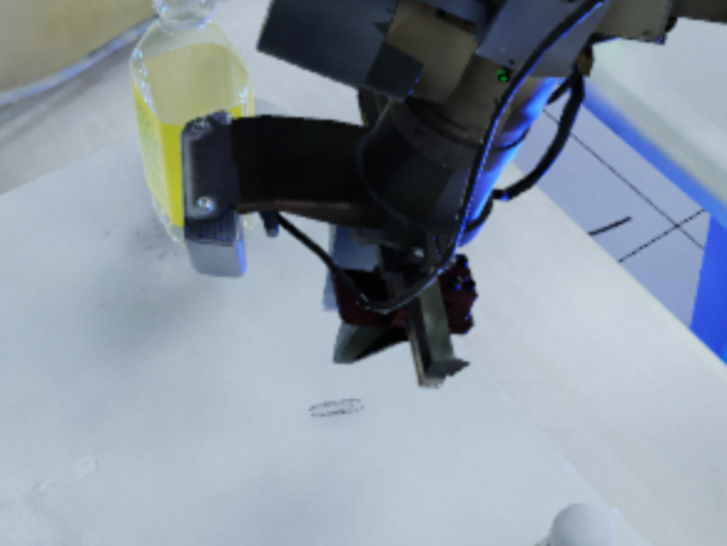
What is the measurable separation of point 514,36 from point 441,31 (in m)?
0.031

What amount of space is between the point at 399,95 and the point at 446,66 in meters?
0.025

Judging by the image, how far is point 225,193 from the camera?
0.515m

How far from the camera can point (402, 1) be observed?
460 mm

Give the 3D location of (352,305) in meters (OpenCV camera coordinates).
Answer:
(-0.005, 0.013, 0.538)

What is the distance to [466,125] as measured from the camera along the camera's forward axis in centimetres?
49.0

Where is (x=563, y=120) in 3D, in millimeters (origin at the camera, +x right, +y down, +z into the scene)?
(81, -61, 523)

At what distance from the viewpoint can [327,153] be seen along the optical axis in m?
0.535

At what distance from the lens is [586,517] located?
0.515 meters

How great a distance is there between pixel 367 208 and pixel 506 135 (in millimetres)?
64

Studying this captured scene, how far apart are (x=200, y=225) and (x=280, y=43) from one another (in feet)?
0.277

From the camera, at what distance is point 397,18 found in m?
0.460

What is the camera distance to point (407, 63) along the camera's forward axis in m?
0.469

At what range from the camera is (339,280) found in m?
0.522

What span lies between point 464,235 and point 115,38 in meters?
0.473

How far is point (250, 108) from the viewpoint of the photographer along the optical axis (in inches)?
26.78

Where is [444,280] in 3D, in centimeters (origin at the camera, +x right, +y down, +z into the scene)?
(3.4, 0.3, 54.0)
